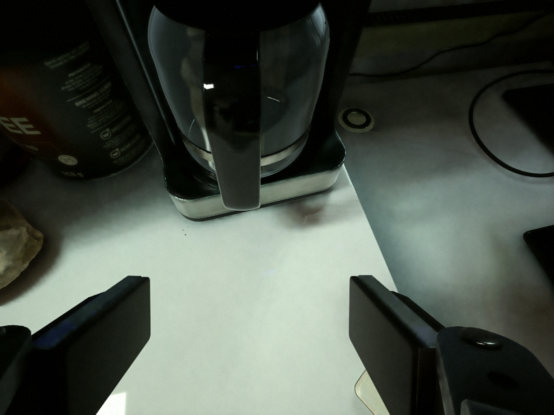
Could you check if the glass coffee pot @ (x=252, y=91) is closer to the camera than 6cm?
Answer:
no
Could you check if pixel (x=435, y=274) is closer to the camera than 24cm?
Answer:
no
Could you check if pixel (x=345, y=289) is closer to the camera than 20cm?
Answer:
no
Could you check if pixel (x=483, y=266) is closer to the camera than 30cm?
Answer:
no
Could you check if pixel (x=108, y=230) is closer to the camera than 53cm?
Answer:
yes
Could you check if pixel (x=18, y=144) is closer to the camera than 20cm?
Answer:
no
